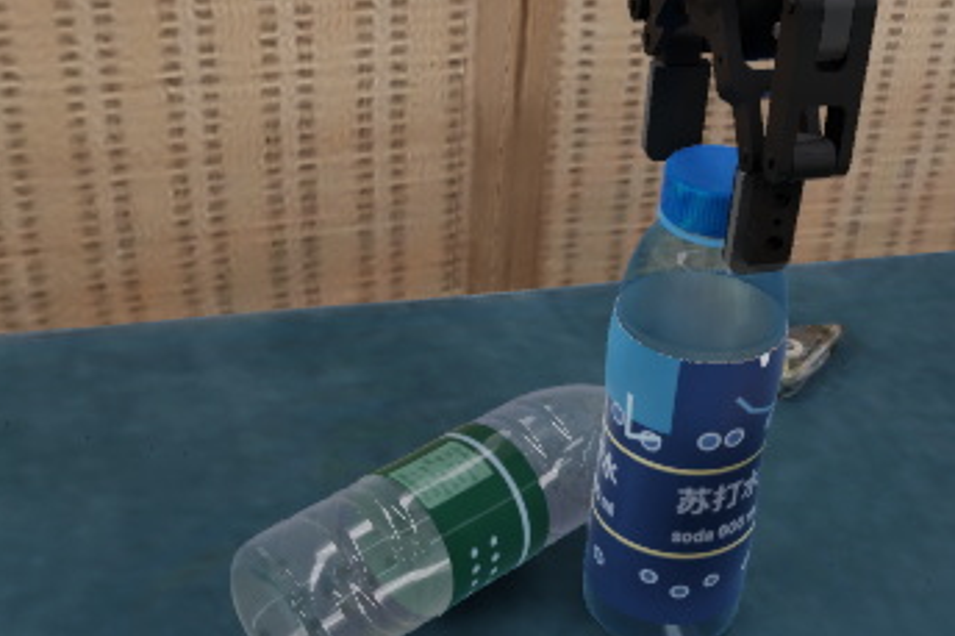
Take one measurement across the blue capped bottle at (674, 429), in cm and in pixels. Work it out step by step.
Real size ≈ 6.4 cm
Endpoints: (602, 416), (765, 447)
Apparent size = sqrt((765 - 602)^2 + (447 - 416)^2) = 166 px
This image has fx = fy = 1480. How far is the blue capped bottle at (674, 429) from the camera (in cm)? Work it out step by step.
Distance = focal length * real size / apparent size = 1480 * 6.4 / 166 = 57.1 cm
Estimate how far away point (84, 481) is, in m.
0.686
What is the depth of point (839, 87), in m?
0.434
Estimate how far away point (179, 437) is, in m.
0.718
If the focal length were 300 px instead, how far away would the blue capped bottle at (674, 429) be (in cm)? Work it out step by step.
Distance = focal length * real size / apparent size = 300 * 6.4 / 166 = 11.6 cm
